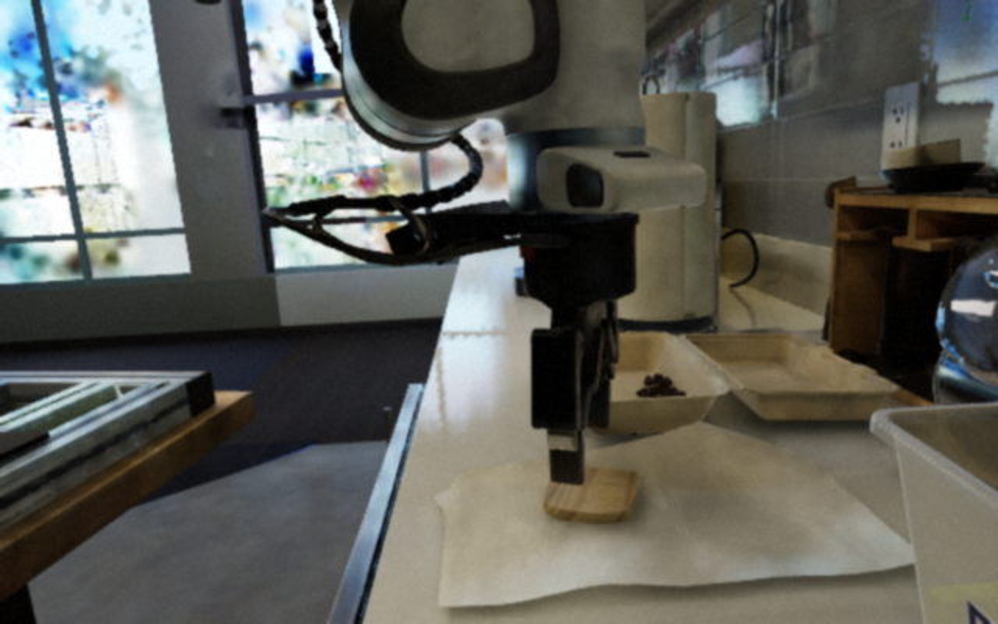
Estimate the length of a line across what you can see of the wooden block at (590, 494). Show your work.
Actual size ≈ 6.4 cm
Edge pixels: (545, 491), (637, 499)
Size in pixels = sqrt((637 - 545)^2 + (499 - 491)^2) = 92 px
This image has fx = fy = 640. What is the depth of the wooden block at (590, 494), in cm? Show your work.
Depth = focal length * actual size / size in pixels = 640 * 6.4 / 92 = 44.5 cm
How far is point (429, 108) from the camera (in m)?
0.337
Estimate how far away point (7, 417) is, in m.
0.553
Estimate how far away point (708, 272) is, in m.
0.819
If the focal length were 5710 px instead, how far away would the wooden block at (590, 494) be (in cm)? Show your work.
Depth = focal length * actual size / size in pixels = 5710 * 6.4 / 92 = 397.2 cm
